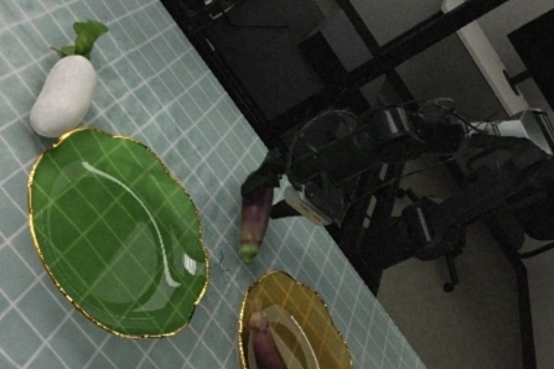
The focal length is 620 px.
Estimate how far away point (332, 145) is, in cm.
86.2
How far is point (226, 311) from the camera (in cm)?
80.9
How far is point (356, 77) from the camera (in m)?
1.102
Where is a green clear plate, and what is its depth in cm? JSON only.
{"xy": [128, 285], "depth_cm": 69.3}
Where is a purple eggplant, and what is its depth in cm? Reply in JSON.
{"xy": [254, 214], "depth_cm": 90.1}
